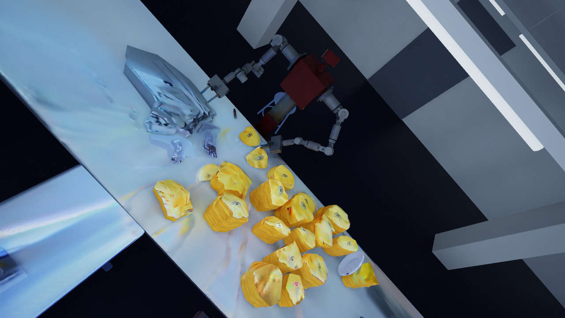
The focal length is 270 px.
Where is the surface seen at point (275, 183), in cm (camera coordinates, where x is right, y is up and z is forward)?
(-4.8, -17.0, 193.4)

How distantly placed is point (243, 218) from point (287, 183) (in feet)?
1.901

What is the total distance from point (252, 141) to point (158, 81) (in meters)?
0.810

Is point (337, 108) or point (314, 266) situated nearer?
point (314, 266)

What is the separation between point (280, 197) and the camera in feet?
6.217

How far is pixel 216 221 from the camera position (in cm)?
171.7

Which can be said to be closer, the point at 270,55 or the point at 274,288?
the point at 274,288

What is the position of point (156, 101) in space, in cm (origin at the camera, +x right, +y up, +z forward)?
(-84.7, 38.6, 183.3)

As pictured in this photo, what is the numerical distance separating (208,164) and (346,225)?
1.121 meters

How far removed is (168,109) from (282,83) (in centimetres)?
84.9

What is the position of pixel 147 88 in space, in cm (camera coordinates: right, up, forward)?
(-91.1, 47.1, 184.3)

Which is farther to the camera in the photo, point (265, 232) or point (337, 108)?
point (337, 108)

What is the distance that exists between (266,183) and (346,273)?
2.928ft

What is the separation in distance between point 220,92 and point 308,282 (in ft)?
4.747

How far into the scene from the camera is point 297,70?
1.987m

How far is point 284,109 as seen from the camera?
2259mm

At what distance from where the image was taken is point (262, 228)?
1.806m

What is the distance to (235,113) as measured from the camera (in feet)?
7.523

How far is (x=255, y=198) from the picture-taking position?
1.977 m

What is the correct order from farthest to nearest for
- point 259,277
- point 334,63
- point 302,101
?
1. point 302,101
2. point 334,63
3. point 259,277

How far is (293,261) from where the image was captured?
174.9cm

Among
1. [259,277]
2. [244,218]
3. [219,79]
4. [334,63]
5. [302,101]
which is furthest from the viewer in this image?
[302,101]

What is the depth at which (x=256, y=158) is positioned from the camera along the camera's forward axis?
2189mm
